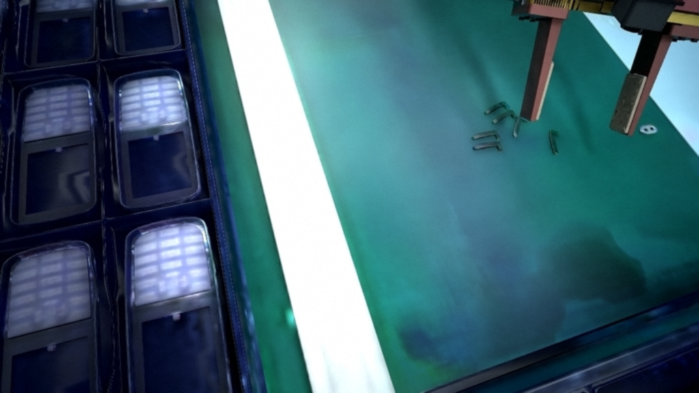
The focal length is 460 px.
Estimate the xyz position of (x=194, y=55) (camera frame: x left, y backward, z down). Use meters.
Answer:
(0.122, -0.363, -0.111)

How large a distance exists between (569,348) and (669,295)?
0.232m

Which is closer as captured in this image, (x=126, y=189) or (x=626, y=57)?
(x=126, y=189)

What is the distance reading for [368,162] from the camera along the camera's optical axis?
1.114 feet

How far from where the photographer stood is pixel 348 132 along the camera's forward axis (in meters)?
0.353

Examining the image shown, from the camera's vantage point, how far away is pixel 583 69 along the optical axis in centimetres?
40.8

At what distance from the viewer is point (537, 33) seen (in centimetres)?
31.9

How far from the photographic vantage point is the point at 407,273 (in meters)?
0.297

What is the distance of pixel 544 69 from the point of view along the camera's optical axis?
30.7 cm

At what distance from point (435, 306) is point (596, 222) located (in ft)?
0.453

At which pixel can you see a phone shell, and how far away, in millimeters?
(175, 276), 279 millimeters

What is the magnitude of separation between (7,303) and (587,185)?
0.388m

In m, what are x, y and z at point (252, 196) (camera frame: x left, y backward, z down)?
(0.067, -0.321, 0.000)

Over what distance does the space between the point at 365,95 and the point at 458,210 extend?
0.121 meters

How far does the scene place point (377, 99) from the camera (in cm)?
37.1

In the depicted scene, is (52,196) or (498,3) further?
(498,3)

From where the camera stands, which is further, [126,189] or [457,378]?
[126,189]

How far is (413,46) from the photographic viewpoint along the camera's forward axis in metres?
0.406
